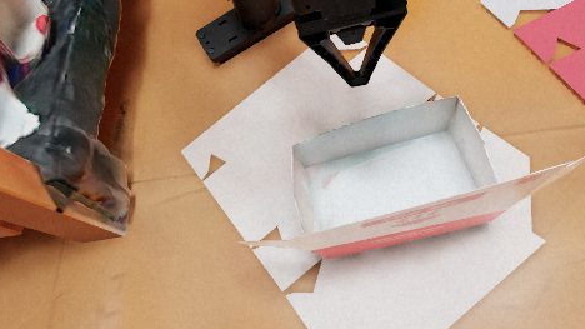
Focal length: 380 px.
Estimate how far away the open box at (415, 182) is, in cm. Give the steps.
Physical size ≈ 13.2 cm
Edges: (397, 108), (429, 236)
Size in pixels = √((429 − 397)² + (236 − 108)²) = 132 px
Distance from the camera = focal length × physical size / size in pixels = 380 × 13.2 / 132 = 38.0 cm
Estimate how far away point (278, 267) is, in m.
0.417
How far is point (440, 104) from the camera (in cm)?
38.6
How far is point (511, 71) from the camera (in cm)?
44.1
